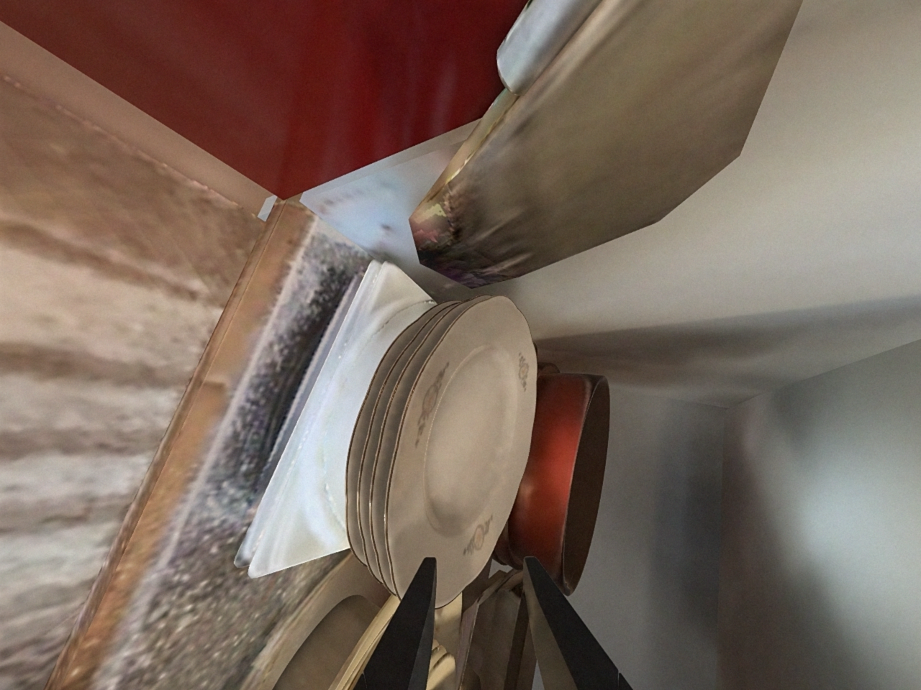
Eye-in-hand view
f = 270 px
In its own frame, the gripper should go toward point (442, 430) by 0.02 m to the left and 0.02 m up.
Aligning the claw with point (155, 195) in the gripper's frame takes 0.19 m to the left and 0.16 m up.
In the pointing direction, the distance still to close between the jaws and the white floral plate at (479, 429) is 0.10 m.
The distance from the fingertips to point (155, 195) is 0.27 m.
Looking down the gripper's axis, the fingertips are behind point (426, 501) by 0.04 m.
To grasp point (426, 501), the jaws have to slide left.
